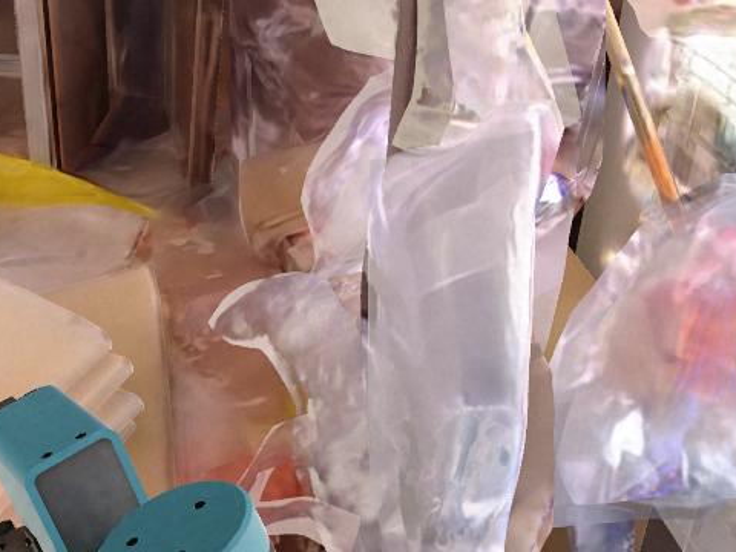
| the point at column 565, row 187 depth estimate | 86.7 cm. |
| the point at column 560, row 213 depth estimate | 84.9 cm. |
| the point at column 284, row 224 depth estimate | 102.7 cm. |
| the point at column 542, row 226 depth estimate | 84.2 cm. |
| the point at column 443, row 514 depth estimate | 59.7 cm. |
